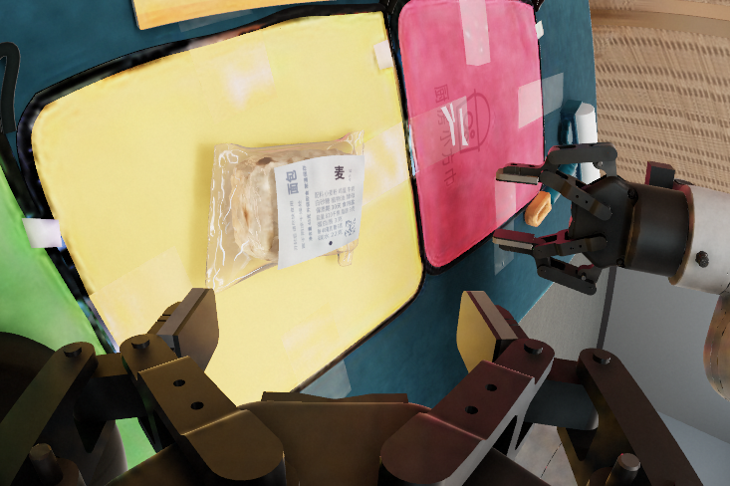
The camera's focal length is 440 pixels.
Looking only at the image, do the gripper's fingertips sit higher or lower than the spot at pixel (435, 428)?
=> higher
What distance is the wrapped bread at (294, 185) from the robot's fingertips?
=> 13 cm
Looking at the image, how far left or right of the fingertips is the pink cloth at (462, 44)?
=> right: 12 cm
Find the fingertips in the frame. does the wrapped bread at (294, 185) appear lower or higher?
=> higher
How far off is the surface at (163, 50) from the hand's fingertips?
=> 19 cm
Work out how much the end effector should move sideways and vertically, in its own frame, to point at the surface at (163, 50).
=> left: 10 cm / up: 11 cm
